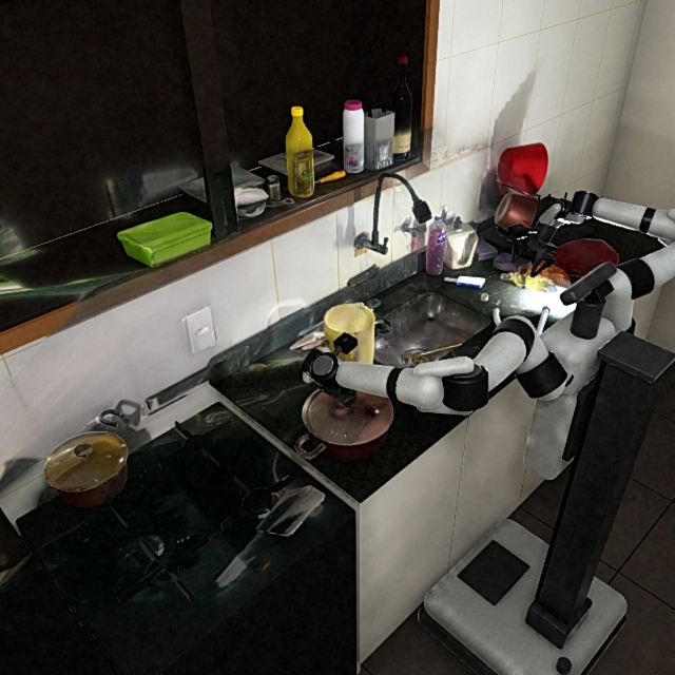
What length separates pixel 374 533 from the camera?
1.69m

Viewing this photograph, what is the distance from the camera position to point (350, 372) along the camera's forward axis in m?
1.30

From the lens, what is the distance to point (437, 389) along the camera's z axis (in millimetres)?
1207

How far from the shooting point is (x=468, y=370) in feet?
3.95

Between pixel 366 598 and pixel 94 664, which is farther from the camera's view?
pixel 366 598

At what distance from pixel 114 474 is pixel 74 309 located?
383 millimetres

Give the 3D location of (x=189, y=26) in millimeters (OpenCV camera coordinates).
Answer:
(-314, -658, 1387)

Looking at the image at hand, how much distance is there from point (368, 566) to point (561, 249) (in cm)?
130.3

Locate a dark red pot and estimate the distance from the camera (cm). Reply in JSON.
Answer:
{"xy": [71, 462], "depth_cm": 150.3}

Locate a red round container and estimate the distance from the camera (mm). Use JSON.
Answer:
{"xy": [521, 175], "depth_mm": 2278}

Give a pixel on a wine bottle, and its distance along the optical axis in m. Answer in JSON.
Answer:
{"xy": [402, 127], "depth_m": 2.004}

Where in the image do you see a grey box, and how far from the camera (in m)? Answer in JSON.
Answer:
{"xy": [377, 123], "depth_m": 1.924}

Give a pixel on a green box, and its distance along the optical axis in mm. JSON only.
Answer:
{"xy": [198, 244], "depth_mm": 1612}

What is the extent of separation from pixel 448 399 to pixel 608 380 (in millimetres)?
438

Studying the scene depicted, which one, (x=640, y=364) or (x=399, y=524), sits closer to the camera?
(x=640, y=364)

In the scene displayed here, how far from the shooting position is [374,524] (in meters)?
1.67

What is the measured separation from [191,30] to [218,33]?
41.3cm

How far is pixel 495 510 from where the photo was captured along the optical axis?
231.0cm

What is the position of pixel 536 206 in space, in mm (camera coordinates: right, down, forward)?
(706, -466, 2324)

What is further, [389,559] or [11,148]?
[389,559]

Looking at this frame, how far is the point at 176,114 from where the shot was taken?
1783mm

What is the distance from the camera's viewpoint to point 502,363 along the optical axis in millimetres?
1266
